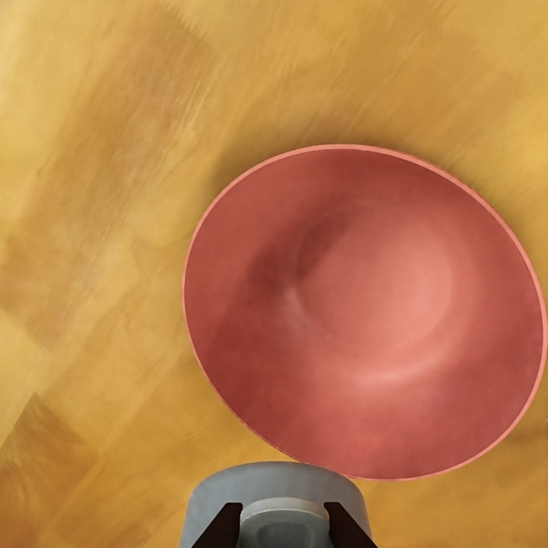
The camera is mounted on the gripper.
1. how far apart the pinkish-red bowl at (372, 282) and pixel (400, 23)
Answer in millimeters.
~133mm
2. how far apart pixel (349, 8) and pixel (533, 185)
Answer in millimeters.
~122mm
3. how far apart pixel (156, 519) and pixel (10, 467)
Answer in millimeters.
~155mm
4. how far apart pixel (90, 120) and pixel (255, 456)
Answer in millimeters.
~251mm
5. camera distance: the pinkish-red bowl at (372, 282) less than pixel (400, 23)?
No
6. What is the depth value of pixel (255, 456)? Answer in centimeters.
Maybe 39.5cm.
